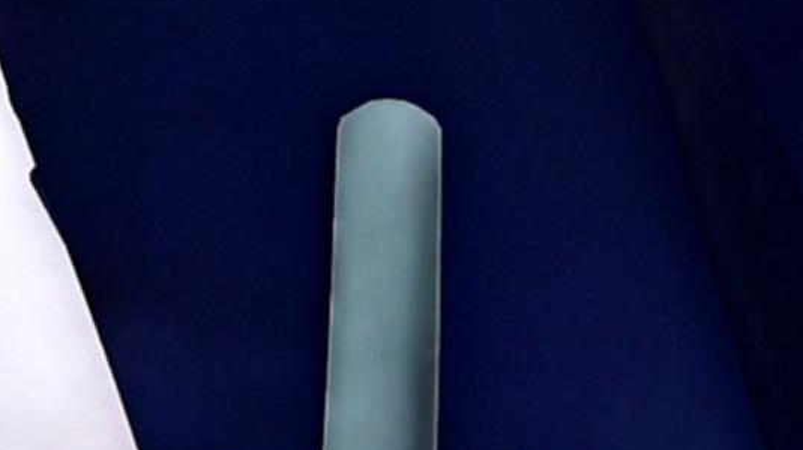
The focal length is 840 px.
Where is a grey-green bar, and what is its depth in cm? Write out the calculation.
Pixel: (398, 270)
Endpoints: (327, 392), (437, 395)
Span in pixels = sqrt((437 - 327)^2 + (395 - 392)^2) = 110 px
Real span: about 1.7 cm
Distance from the camera = focal length * real span / span in pixels = 840 * 1.7 / 110 = 13.0 cm
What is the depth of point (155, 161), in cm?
14.7
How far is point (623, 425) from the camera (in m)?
0.151
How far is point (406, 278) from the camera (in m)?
0.132
